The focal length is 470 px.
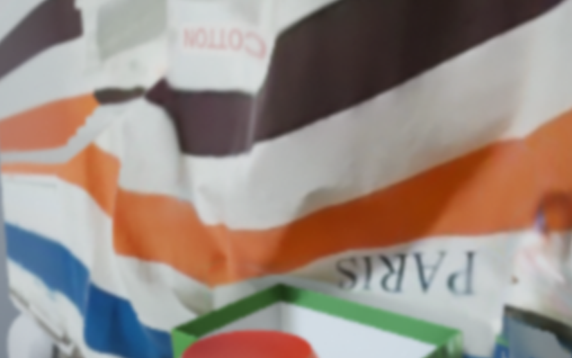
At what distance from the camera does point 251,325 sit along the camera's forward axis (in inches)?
16.35

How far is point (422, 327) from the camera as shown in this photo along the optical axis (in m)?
0.343

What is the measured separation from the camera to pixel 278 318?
1.449 feet

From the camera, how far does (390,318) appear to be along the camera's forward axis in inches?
14.22

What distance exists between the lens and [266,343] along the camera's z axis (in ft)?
0.391

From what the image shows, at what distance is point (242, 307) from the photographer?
40.7 centimetres
